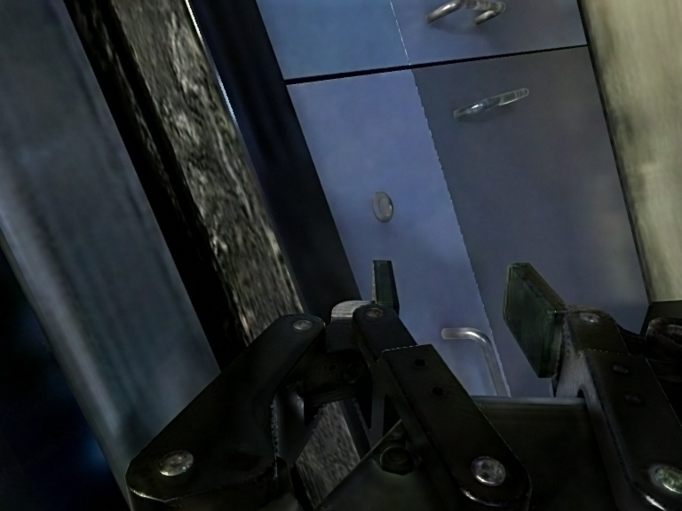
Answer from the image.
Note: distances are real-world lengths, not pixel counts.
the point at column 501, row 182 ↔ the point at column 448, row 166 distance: 10 cm.
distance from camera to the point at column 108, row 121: 23 cm.
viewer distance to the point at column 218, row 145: 23 cm.
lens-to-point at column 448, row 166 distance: 38 cm.
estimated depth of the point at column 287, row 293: 23 cm.
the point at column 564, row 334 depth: 12 cm.
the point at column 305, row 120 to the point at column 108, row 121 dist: 10 cm.
